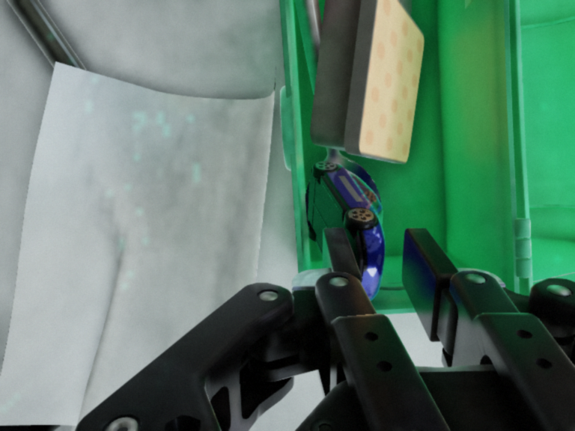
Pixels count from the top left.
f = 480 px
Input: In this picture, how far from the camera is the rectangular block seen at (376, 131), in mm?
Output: 177 millimeters
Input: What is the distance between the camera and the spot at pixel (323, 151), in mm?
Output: 228 millimeters
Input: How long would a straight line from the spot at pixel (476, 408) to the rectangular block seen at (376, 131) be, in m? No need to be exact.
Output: 0.11 meters
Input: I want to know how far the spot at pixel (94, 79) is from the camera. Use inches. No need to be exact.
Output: 8 inches
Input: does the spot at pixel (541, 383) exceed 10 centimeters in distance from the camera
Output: no
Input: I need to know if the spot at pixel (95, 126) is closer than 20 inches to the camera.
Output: yes
